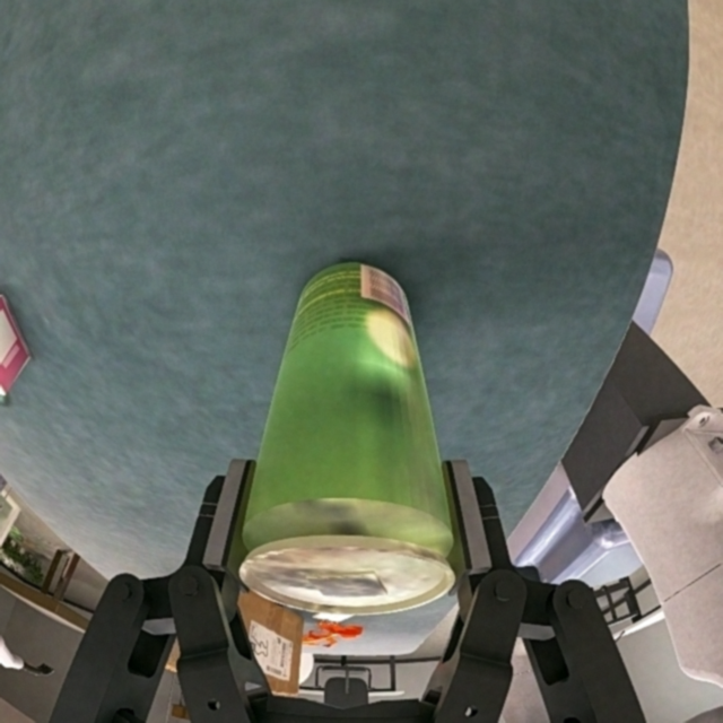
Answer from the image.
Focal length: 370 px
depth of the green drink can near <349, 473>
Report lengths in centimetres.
8.0 cm
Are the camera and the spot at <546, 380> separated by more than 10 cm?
Yep
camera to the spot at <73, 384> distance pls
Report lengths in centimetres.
23.1 cm
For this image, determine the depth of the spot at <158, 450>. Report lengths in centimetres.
27.1 cm
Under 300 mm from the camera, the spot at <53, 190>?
Yep
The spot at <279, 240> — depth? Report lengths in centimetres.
17.3 cm
